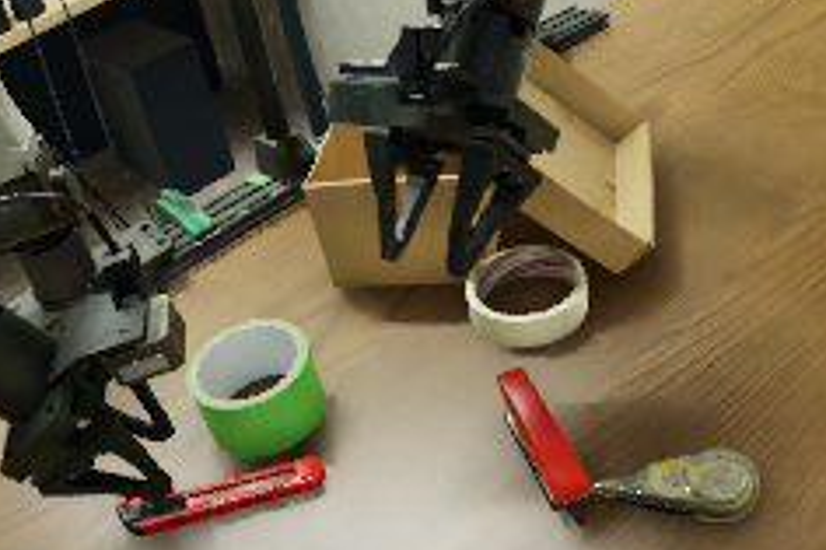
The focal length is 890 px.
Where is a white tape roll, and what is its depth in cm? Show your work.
Location: (488, 271)
Endpoints: (465, 296), (588, 296)
Size in the image = 588 - 465 = 123 px
True size ~ 9.1 cm
Distance from the camera = focal length * true size / size in the image = 890 * 9.1 / 123 = 65.8 cm
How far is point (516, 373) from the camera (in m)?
0.569
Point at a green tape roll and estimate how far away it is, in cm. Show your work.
Location: (292, 408)
Endpoints: (203, 415), (314, 360)
Size in the image = sqrt((314 - 203)**2 + (415 - 360)**2) = 124 px
True size ~ 8.5 cm
Distance from the camera = focal length * true size / size in the image = 890 * 8.5 / 124 = 61.0 cm
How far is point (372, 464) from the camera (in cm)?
58.2
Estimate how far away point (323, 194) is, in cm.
67.1
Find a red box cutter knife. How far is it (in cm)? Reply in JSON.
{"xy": [260, 481], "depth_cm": 57.4}
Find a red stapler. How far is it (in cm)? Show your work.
Location: (533, 443)
Endpoints: (500, 371), (580, 511)
Size in the image = sqrt((580 - 500)**2 + (511 - 371)**2) = 161 px
True size ~ 10.3 cm
Distance from the camera = focal length * true size / size in the image = 890 * 10.3 / 161 = 56.9 cm
